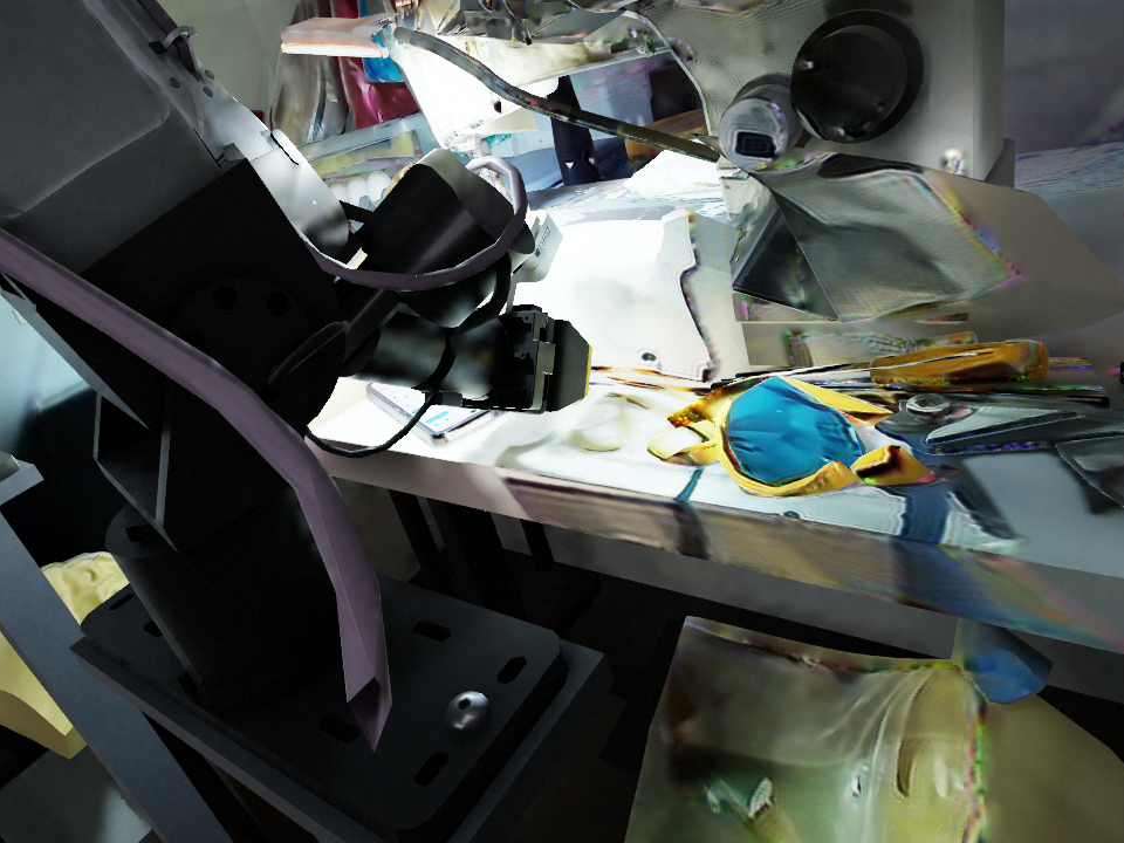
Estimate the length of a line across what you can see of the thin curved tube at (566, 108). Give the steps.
Physical size ≈ 17.5 cm
Edge pixels: (393, 36), (664, 149)
Apparent size = sqrt((664 - 393)^2 + (149 - 36)^2) = 294 px
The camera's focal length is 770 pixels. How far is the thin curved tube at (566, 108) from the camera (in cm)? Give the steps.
Depth = focal length * physical size / apparent size = 770 * 17.5 / 294 = 45.8 cm
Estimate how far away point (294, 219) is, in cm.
38.9
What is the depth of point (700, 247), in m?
0.467
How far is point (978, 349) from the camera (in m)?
0.414
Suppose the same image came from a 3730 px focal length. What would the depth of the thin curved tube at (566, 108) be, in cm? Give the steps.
Depth = focal length * physical size / apparent size = 3730 * 17.5 / 294 = 222.0 cm
